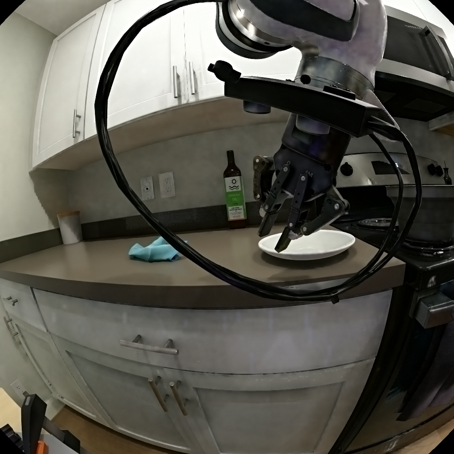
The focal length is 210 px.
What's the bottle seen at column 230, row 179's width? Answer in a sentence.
The bottle seen at column 230, row 179 measures 7.4 cm across.
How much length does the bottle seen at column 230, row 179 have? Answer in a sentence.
From one end to the other, the bottle seen at column 230, row 179 is roughly 30.2 cm.
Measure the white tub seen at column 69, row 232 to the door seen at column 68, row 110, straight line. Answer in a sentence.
A string stretched from the white tub seen at column 69, row 232 to the door seen at column 68, row 110 would measure 65.3 cm.
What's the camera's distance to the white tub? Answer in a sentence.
From the lens, the white tub is about 94.8 cm away.
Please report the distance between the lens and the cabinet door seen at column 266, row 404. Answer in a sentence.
From the lens, the cabinet door seen at column 266, row 404 is about 35.8 cm away.
